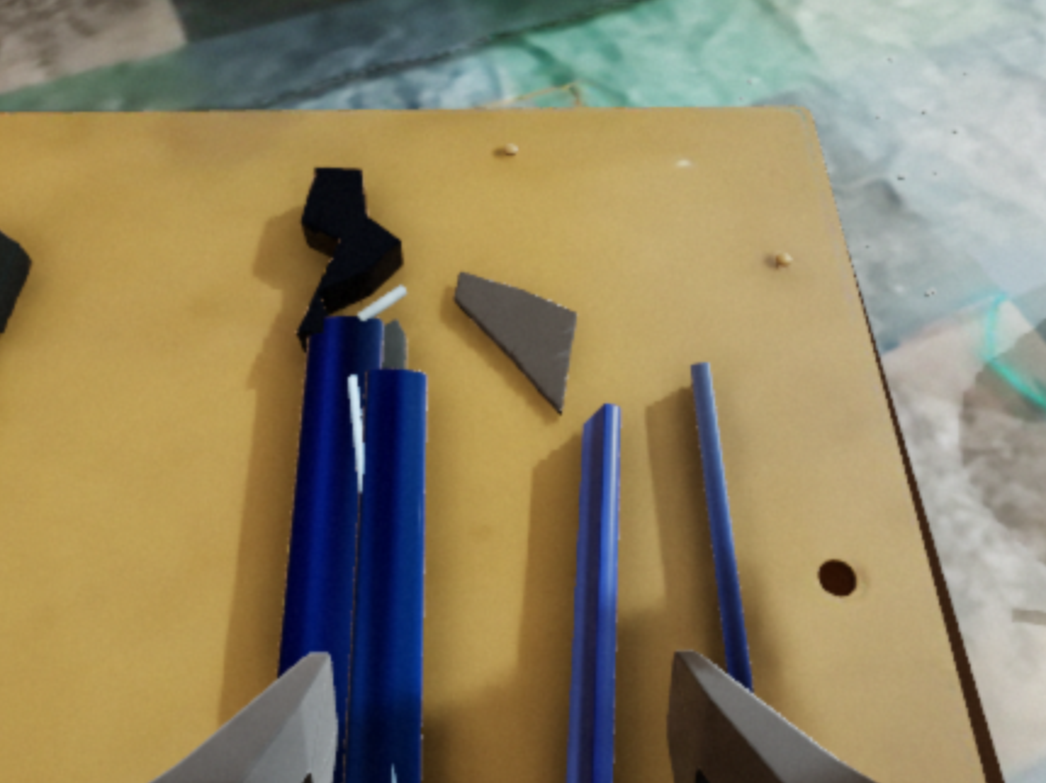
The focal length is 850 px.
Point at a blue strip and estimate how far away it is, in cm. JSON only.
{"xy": [380, 701], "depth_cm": 15.7}
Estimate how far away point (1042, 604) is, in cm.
20.3
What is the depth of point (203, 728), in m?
0.167
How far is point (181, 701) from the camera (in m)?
0.169
